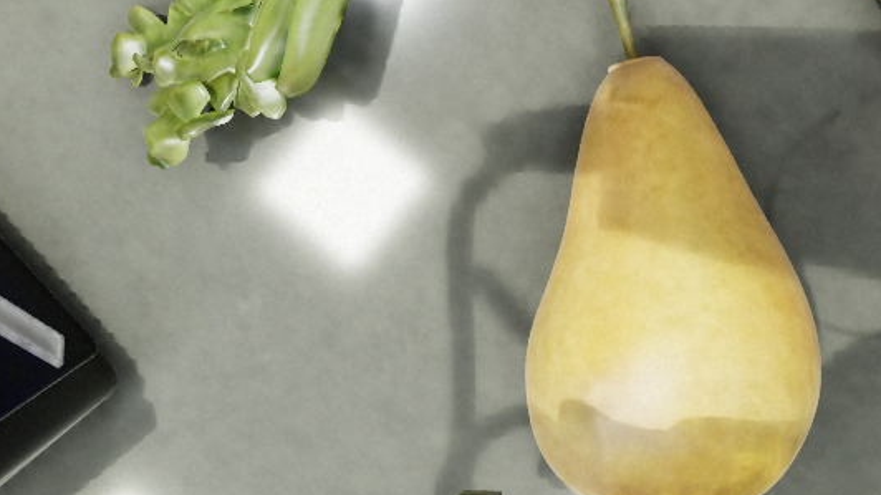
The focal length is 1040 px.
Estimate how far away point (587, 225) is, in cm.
22.6
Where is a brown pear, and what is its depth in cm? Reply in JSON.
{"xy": [678, 259], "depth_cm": 21.2}
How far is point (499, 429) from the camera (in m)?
0.276
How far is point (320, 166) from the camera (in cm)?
26.4
